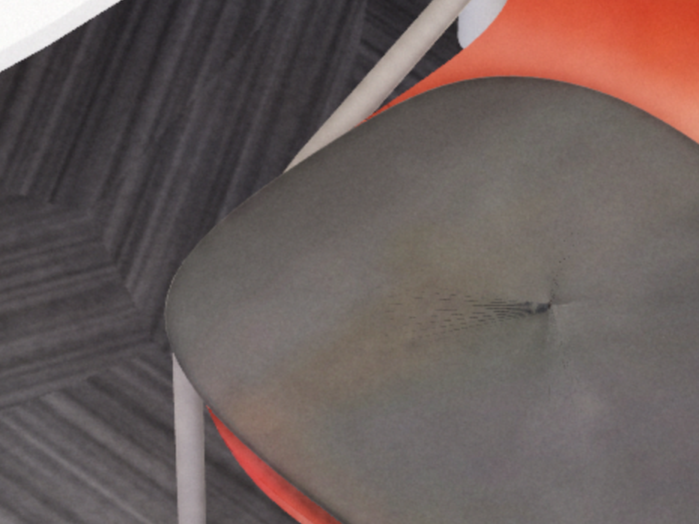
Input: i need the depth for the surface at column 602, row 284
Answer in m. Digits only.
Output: 2.36
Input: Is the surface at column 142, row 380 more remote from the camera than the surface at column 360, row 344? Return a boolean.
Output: true
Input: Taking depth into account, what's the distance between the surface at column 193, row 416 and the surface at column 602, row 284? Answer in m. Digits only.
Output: 0.33
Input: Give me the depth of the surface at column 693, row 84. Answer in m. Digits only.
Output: 2.45
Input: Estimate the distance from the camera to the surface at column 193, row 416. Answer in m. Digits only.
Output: 2.46
